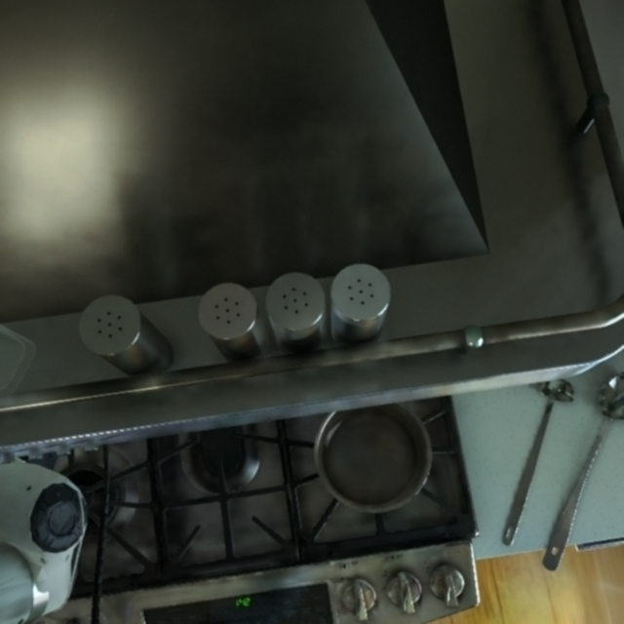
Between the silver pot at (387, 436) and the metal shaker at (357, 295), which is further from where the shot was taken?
the silver pot
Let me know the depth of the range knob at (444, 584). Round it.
around 114 centimetres
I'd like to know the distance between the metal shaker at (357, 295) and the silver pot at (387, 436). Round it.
around 85 centimetres
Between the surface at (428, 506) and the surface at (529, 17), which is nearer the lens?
the surface at (529, 17)
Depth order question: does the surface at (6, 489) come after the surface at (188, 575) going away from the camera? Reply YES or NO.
NO
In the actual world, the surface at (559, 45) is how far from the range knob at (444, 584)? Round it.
around 88 centimetres
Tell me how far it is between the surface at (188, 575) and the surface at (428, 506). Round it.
around 41 centimetres
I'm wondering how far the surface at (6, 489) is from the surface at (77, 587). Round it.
around 43 centimetres
